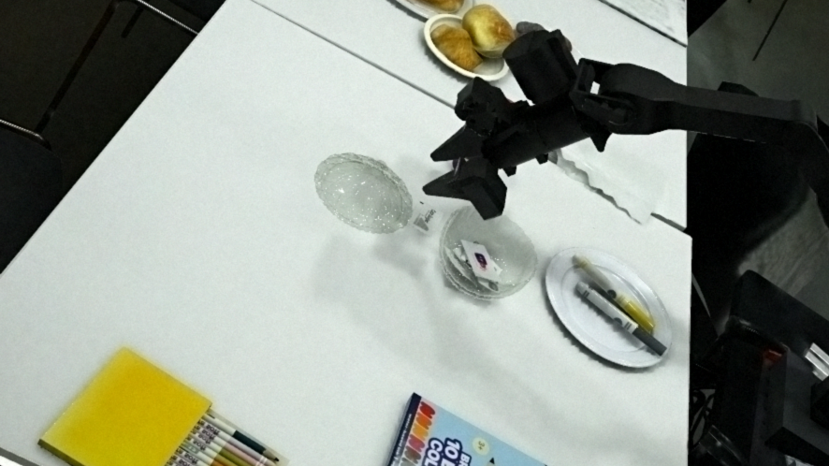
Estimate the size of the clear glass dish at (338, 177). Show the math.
Actual span ≈ 12.7 cm
Opposite edges: (314, 179), (412, 207)
Span in the image = sqrt((412 - 314)^2 + (207 - 179)^2) = 102 px
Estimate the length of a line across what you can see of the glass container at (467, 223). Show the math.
Actual span ≈ 12.4 cm
Opposite edges: (438, 241), (536, 271)
Span in the image = sqrt((536 - 438)^2 + (271 - 241)^2) = 102 px
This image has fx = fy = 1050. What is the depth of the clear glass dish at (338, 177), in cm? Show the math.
Depth = focal length * actual span / span in the image = 1050 * 12.7 / 102 = 130.7 cm
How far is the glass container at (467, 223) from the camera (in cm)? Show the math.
Depth = focal length * actual span / span in the image = 1050 * 12.4 / 102 = 127.6 cm
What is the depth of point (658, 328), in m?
1.363
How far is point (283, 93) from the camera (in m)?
1.355
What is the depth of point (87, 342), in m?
0.970
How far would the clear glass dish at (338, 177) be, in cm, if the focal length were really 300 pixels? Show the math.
Depth = focal length * actual span / span in the image = 300 * 12.7 / 102 = 37.4 cm
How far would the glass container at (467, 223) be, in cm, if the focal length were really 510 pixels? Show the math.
Depth = focal length * actual span / span in the image = 510 * 12.4 / 102 = 62.0 cm
